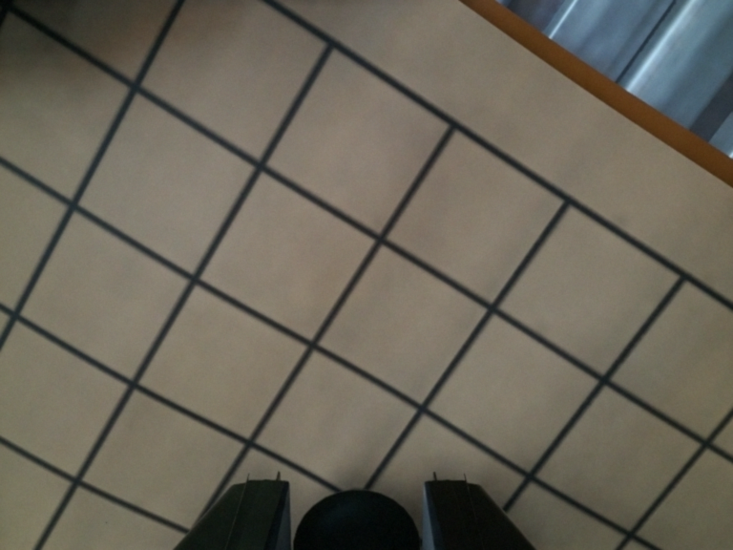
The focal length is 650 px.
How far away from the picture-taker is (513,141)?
108mm

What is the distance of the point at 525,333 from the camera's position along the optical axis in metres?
0.116

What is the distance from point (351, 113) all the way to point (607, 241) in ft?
0.158

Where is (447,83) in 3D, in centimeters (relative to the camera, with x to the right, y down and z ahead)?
(1.3, -3.1, 10.5)

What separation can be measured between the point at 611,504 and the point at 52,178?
11.5cm

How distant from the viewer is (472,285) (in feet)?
0.375

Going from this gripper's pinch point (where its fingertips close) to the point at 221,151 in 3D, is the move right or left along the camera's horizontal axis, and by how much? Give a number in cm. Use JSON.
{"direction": "left", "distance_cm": 2.2}

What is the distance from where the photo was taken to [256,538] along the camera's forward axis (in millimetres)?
87

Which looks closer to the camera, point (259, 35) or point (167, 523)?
point (259, 35)

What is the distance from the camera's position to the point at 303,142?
4.19 inches

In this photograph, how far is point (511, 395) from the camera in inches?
4.64

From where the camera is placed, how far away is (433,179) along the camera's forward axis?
109 millimetres

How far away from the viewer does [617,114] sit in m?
0.107

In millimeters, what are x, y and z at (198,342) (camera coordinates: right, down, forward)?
(-29, 12, 114)

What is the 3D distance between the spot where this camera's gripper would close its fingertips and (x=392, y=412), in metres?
0.020

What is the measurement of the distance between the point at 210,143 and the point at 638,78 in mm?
75

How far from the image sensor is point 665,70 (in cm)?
11.4

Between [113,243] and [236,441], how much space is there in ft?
0.137

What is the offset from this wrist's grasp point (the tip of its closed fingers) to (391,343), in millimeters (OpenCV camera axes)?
(6, -28, 9)

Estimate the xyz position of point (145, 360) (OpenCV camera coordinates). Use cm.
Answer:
(-3.9, 1.5, 11.5)

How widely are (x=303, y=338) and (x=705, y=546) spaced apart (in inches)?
3.43

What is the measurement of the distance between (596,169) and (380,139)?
0.120 feet
